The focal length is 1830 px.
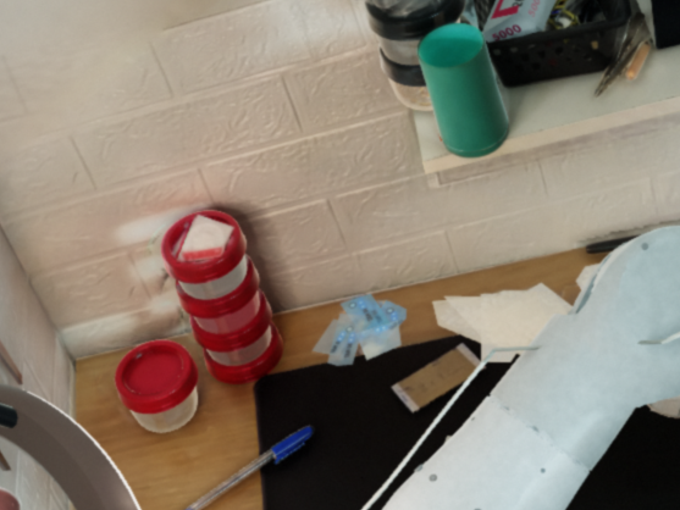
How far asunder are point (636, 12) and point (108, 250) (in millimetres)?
557

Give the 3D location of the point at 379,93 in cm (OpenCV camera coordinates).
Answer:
(3.5, -14.4, 162.8)

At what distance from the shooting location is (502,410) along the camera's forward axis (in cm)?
116.4

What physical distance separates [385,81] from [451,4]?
248mm

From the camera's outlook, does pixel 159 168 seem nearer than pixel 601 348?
No

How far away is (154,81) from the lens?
159.4cm

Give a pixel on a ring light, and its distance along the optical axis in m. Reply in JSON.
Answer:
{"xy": [73, 447], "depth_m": 0.988}

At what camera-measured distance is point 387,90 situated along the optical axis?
162.8cm

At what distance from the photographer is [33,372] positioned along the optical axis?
1681 mm

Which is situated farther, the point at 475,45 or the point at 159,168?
the point at 159,168

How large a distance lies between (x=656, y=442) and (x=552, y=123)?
1.121 ft

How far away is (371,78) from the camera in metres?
1.616

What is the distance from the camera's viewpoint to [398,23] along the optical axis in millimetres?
1376

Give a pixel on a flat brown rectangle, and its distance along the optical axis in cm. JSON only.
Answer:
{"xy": [444, 367], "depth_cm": 170.3}

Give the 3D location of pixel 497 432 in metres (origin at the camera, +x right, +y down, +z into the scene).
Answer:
(0.100, 0.112, 1.157)

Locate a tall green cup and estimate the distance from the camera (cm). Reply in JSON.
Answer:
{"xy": [458, 70], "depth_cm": 134.5}

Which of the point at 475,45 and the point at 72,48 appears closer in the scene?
the point at 475,45

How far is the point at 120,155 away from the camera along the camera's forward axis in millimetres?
1648

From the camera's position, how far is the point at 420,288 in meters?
1.788

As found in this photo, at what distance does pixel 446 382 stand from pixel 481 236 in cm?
15.8
